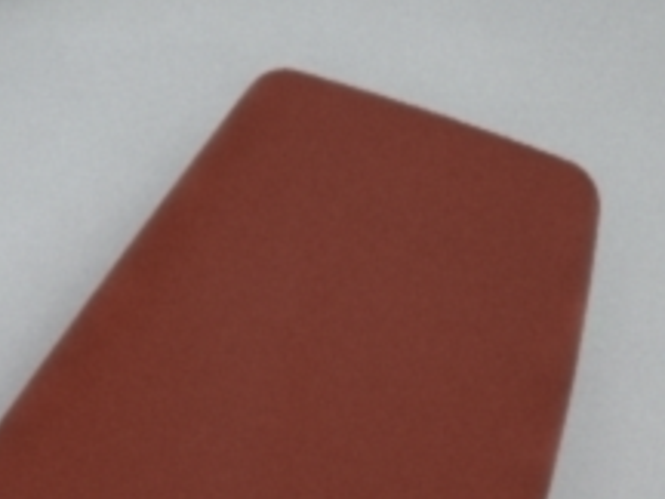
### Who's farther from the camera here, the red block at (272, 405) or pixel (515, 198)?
pixel (515, 198)

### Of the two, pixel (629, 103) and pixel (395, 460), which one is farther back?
pixel (629, 103)

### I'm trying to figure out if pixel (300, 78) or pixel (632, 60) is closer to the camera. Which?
pixel (300, 78)

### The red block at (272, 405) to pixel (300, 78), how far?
about 62 millimetres

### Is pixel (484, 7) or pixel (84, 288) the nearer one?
pixel (84, 288)

